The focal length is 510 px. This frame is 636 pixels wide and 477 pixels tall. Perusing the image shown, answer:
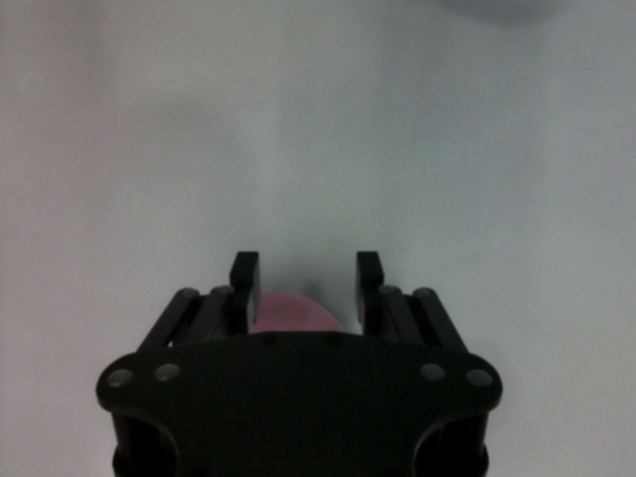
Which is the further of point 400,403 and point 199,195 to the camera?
point 199,195

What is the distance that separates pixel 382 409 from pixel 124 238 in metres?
0.21

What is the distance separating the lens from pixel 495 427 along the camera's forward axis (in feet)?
0.98

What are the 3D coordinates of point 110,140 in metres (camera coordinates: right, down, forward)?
(-0.110, -0.052, 0.274)

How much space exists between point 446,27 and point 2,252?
0.896 ft

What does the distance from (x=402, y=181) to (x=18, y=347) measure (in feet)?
0.73

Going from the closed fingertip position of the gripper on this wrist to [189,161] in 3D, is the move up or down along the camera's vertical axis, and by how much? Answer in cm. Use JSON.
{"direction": "up", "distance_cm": 5.6}

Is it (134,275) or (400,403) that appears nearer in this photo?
(400,403)

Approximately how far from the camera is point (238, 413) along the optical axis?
0.343 ft

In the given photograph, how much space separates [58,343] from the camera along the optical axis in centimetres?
26.9

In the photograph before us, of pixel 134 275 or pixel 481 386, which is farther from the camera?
pixel 134 275

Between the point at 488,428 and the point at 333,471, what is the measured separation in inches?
9.41

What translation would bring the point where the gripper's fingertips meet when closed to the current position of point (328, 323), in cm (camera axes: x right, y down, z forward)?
(0.8, 2.5, 5.7)

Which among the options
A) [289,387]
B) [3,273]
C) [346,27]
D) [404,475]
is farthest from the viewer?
[346,27]

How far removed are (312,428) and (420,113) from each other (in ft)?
0.76

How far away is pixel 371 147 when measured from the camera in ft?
0.96

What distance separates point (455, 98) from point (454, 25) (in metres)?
0.04

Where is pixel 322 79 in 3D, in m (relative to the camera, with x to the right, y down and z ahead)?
(0.003, -0.090, 0.289)

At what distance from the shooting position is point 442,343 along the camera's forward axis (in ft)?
0.43

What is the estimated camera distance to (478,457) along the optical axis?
0.398 feet

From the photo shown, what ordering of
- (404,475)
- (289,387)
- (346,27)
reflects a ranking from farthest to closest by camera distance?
1. (346,27)
2. (289,387)
3. (404,475)

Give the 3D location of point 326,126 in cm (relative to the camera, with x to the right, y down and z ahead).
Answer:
(0.5, -6.3, 28.9)

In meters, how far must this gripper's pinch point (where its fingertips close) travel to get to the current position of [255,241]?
0.11

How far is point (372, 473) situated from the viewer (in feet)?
0.30

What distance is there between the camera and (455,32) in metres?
0.30

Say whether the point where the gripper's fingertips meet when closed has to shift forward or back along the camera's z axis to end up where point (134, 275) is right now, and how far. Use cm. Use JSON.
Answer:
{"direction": "forward", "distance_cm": 9.3}

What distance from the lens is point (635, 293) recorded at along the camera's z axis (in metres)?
0.31
